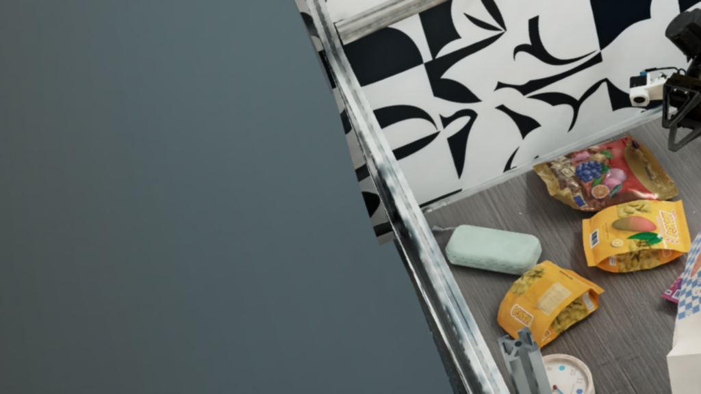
how far between the yellow-orange snack bag at <664, 224> and the pale green case at <477, 241>
(Unit: m) Format: JSON Answer: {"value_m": 0.34}
Say which is more distant from the camera: pixel <459, 315> or the yellow-orange snack bag at <664, 224>. Format: JSON Answer: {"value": "yellow-orange snack bag at <664, 224>"}
In three-dimensional space, how far apart are pixel <684, 135> and pixel <662, 353>? (Unit: m) Format: JSON Answer: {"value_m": 0.52}
depth from camera for the pale green case at <477, 241>
(Unit: m) Format: JSON Answer: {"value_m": 2.63}
I need the actual distance from pixel <318, 28> to pixel <640, 169>, not the on-screen one. (Unit: m) Format: JSON Answer: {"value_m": 0.66}
Along the viewing direction, how far away is pixel <684, 135>? (Unit: m) Format: JSON Answer: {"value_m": 2.72}
Which is nearer to us in this shot, pixel <662, 353> or pixel <435, 215>? Format: JSON Answer: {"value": "pixel <662, 353>"}
